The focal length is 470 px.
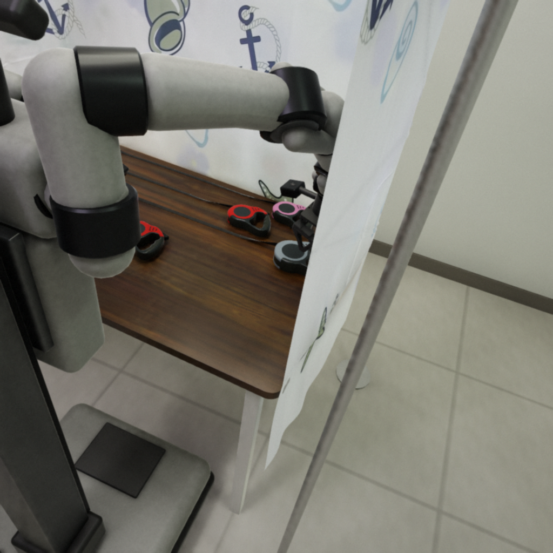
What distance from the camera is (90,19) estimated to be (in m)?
1.34

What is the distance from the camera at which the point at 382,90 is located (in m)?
0.65

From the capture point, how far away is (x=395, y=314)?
7.030 ft

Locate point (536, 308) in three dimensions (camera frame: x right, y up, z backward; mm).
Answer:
(1266, -154, -2286)

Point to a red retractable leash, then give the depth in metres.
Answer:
[246,222], 1.229 metres

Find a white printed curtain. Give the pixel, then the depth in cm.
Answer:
(393,100), 74.6 cm

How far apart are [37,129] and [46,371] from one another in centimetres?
146.2

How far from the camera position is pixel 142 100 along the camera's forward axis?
0.47 metres

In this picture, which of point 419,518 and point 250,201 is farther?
point 419,518

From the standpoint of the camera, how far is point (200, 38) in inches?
47.56

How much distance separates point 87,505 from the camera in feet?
3.61

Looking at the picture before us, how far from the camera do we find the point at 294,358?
875 millimetres

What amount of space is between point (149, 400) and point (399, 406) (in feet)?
3.05

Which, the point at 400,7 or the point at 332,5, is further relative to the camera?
the point at 332,5

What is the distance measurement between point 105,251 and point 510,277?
216.5cm

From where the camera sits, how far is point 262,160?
132.0 centimetres

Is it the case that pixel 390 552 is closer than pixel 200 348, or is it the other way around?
pixel 200 348

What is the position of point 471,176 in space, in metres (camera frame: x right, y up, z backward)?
(0.843, 0.433, -2.029)

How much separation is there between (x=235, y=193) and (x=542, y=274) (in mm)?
1596
